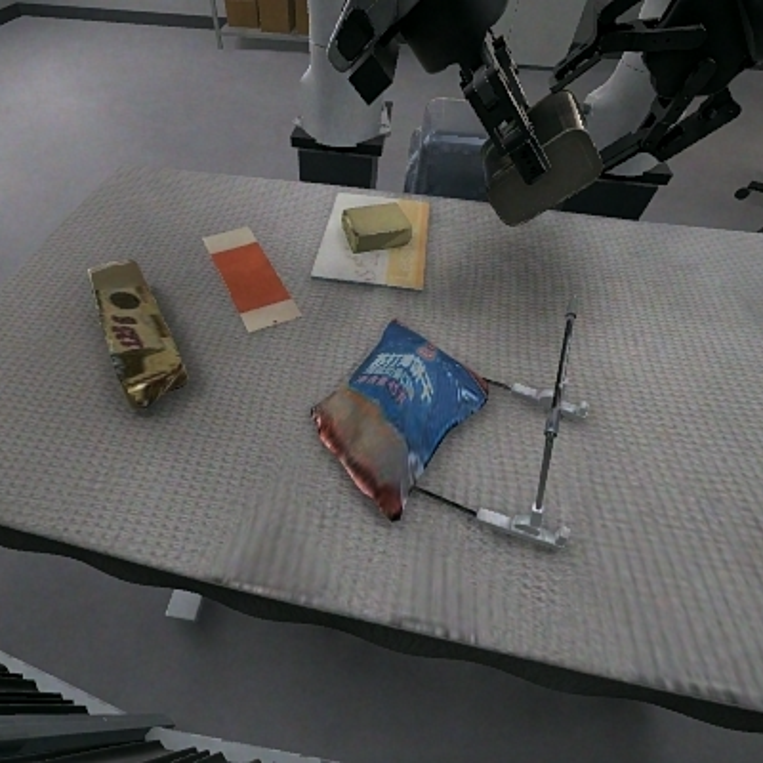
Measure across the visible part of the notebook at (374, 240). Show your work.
True size ~ 14.5 cm
Opposite edges: (324, 235), (425, 247)
Size in pixels = sqrt((425 - 324)**2 + (247 - 235)**2) = 102 px
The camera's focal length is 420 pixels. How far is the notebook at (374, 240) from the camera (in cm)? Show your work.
Depth = focal length * true size / size in pixels = 420 * 14.5 / 102 = 59.7 cm
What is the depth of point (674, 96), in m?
0.344
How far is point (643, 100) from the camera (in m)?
0.656
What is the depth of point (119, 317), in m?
0.451
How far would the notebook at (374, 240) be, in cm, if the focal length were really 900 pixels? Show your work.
Depth = focal length * true size / size in pixels = 900 * 14.5 / 102 = 127.9 cm
